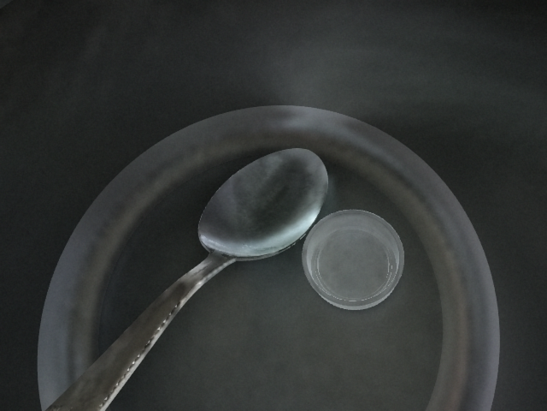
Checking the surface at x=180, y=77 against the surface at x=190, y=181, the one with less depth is the surface at x=180, y=77.
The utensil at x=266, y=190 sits 14.0 centimetres from the camera.
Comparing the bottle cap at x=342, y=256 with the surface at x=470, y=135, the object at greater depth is the bottle cap at x=342, y=256.
